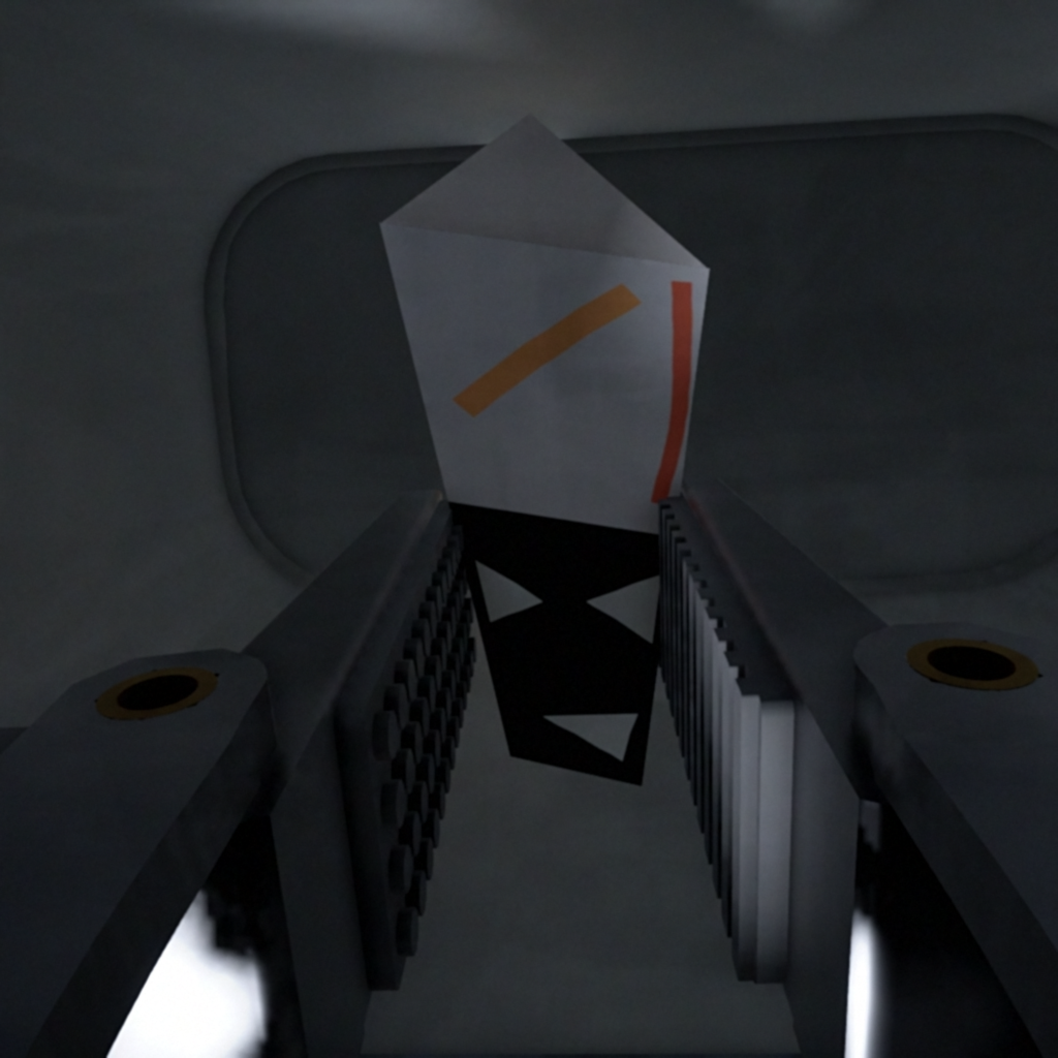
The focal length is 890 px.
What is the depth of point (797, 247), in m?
0.249
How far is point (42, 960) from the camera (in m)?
0.028
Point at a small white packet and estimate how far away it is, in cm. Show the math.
Location: (537, 341)
Opposite edges: (514, 124), (654, 693)
Apparent size = √((654 − 514)² + (693 − 124)²) = 586 px
True size ≈ 6.5 cm
Depth = focal length × true size ÷ apparent size = 890 × 6.5 ÷ 586 = 9.9 cm
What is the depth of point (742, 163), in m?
0.244
